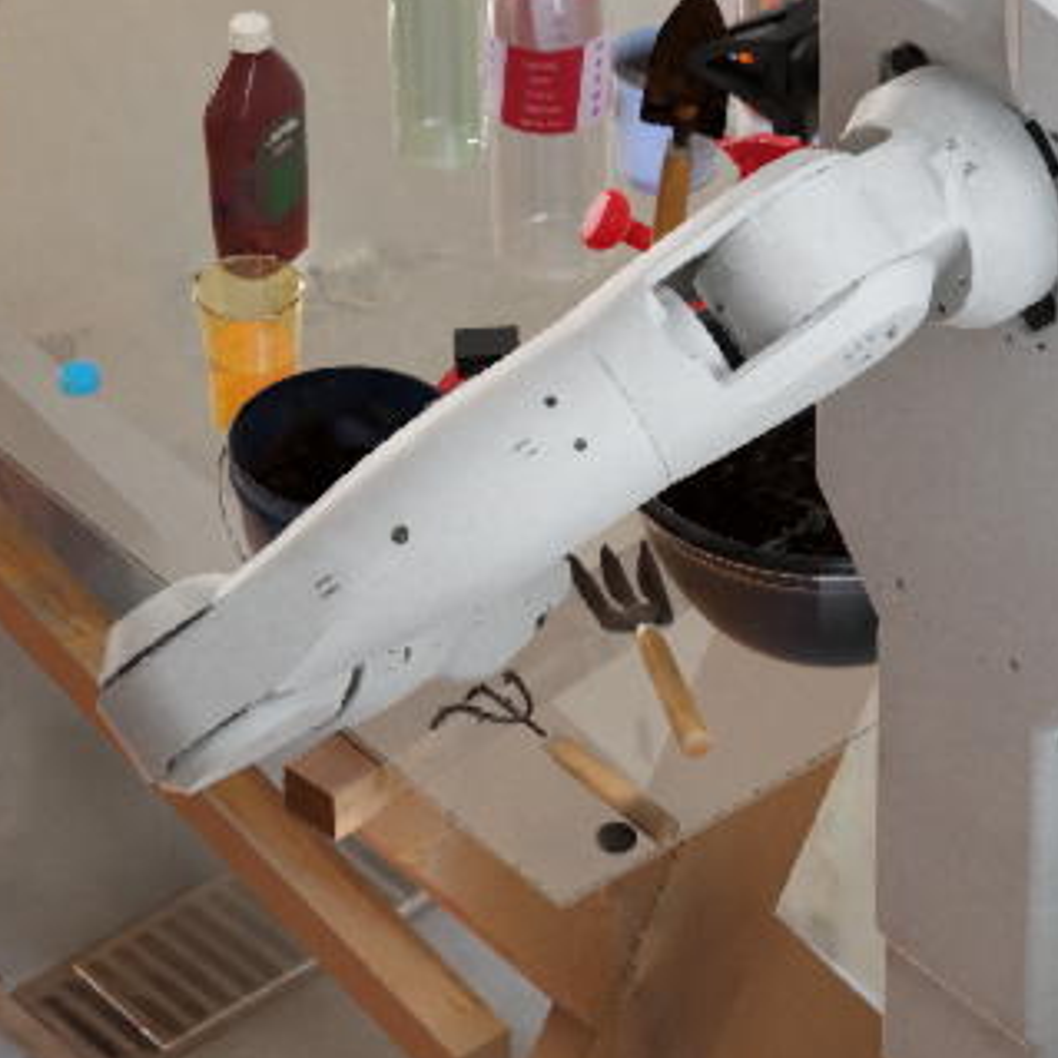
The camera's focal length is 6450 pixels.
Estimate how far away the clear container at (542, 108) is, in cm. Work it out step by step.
Actual span: about 9.1 cm
Opposite edges: (487, 111), (612, 106)
Apparent span = sqrt((612 - 487)^2 + (111 - 106)^2) = 125 px
Distance = focal length * actual span / apparent span = 6450 * 9.1 / 125 = 469.6 cm
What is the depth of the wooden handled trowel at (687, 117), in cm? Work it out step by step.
Actual span: about 5.9 cm
Opposite edges: (640, 117), (725, 117)
Apparent span = 725 - 640 = 85 px
Distance = focal length * actual span / apparent span = 6450 * 5.9 / 85 = 447.7 cm
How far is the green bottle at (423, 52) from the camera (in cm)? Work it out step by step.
Actual span: about 7.2 cm
Opposite edges: (388, 54), (483, 51)
Apparent span = sqrt((483 - 388)^2 + (54 - 51)^2) = 95 px
Distance = focal length * actual span / apparent span = 6450 * 7.2 / 95 = 488.8 cm
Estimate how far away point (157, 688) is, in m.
3.679
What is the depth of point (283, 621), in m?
3.662
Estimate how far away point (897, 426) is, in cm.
396.6
